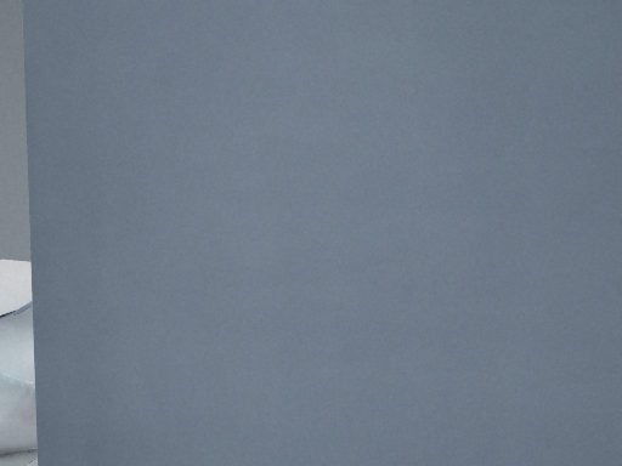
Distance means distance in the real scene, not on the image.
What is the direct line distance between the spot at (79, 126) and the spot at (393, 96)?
0.136 metres
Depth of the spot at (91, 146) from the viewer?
0.245 metres
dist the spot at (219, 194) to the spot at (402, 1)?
0.100 metres
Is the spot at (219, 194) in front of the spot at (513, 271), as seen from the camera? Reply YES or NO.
NO
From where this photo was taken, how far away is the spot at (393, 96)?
0.204 metres
